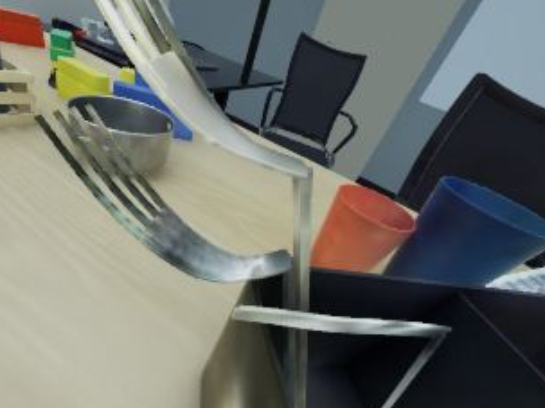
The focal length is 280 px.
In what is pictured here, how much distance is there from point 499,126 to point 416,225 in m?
0.581

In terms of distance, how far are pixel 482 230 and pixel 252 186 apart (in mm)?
271

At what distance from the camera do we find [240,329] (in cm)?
9.7

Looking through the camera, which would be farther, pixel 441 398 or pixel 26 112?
pixel 26 112

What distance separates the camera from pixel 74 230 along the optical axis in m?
0.217

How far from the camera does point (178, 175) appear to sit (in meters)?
0.367

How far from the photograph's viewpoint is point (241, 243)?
290mm

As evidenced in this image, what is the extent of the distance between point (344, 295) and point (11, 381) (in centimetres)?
17.6

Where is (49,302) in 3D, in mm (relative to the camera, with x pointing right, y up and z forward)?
(-149, -67, 157)

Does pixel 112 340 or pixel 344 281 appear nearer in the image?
pixel 344 281

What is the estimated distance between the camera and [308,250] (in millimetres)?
83

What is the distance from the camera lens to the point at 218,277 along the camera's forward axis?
81 millimetres

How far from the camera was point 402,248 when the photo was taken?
27.6cm

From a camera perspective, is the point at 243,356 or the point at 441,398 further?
the point at 441,398

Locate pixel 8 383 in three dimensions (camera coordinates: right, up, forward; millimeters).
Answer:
(-138, -94, 113)

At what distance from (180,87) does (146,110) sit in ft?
1.236

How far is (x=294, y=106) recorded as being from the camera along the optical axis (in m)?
1.981
